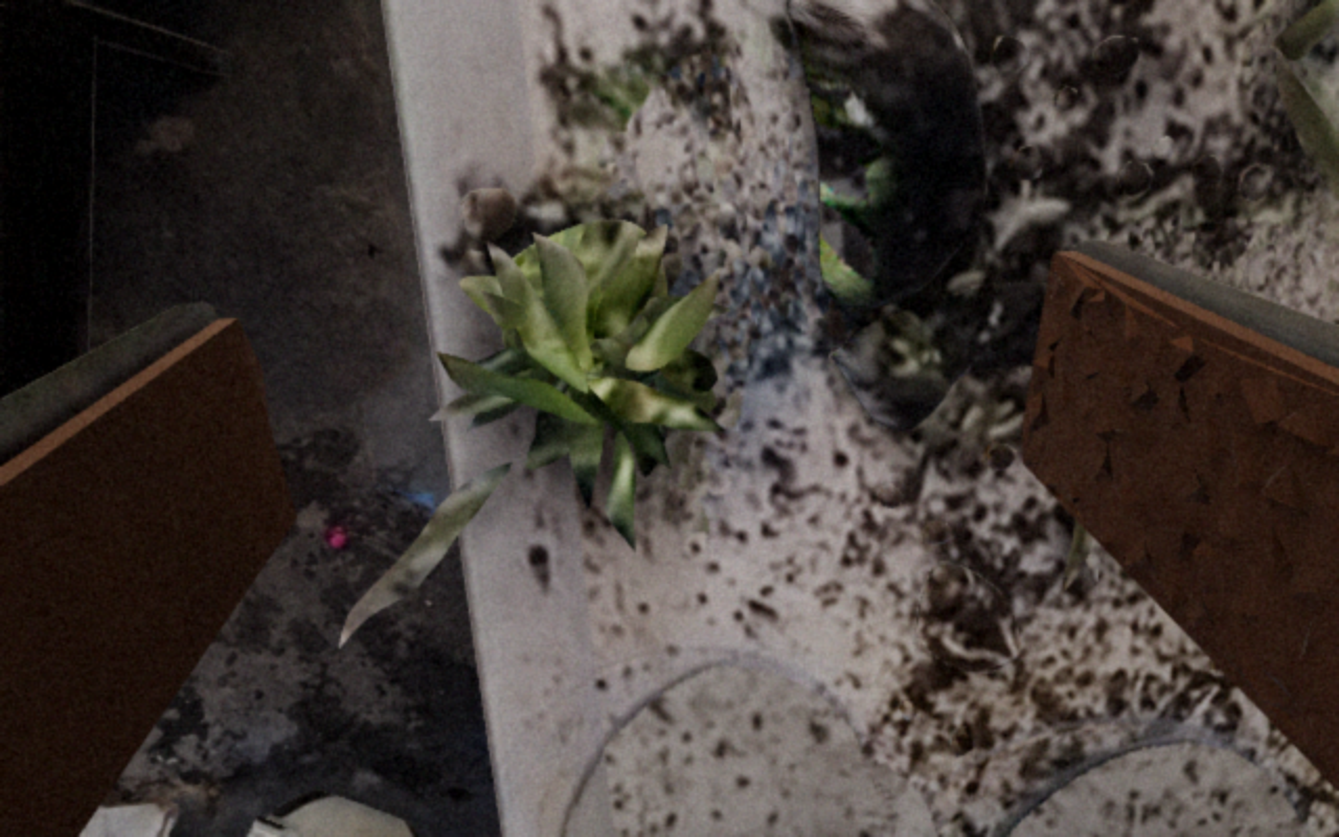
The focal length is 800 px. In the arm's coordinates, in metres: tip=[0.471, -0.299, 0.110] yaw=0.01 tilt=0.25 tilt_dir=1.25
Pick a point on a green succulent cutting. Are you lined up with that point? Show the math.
Green succulent cutting: at (618, 323)
Going straight down, the gripper lands at: (612, 328)
Gap right in the image ≈ 0.001 m
Gap up in the image ≈ 0.000 m
Image right, in the arm's axes = (cos(yaw), sin(yaw)) = (cos(0.01), sin(0.01)) = (1.000, 0.010)
Image up, in the arm's axes = (-sin(yaw), cos(yaw)) = (-0.010, 1.000)
Move = gap right × image right + gap up × image up = 0.001 × (1.000, 0.010) + 0.000 × (-0.010, 1.000) = (0.001, 0.000) m
New position = tip + move = (0.471, -0.299) + (0.001, 0.000) = (0.472, -0.299) m
Distance to move = √(0.001² + 0.000²) = 0.001 m
Lined up (within 0.02 m)? 0.001 < 0.02, so yes
